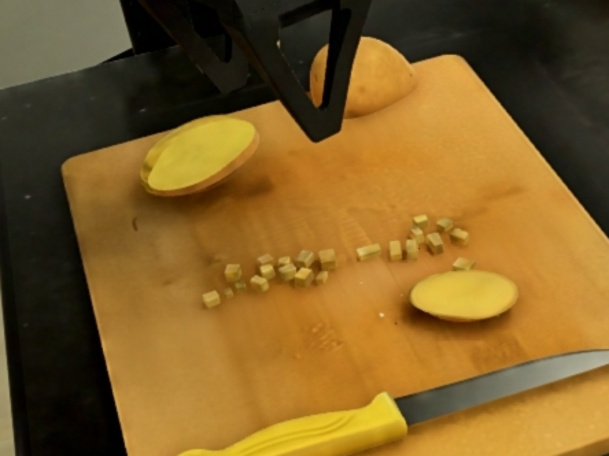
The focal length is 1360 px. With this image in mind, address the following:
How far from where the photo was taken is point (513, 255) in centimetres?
63.9

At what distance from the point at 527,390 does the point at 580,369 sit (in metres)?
0.025

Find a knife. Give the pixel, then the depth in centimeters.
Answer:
(287, 451), 54.4 centimeters

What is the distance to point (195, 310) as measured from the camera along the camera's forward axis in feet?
2.123

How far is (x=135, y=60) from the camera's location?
2.907 ft

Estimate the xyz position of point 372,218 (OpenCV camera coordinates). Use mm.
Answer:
(34, -5, 683)

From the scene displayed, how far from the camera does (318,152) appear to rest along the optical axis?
0.741 meters

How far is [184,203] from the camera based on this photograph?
723mm

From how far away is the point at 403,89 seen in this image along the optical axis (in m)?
0.772

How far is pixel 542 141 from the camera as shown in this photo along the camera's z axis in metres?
0.732

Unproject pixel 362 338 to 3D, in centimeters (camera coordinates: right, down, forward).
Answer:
(2.6, 5.0, 60.9)

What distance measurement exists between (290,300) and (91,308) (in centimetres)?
10.5

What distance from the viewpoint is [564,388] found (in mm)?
560

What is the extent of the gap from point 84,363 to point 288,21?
193 mm

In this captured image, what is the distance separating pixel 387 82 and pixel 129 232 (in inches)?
6.61
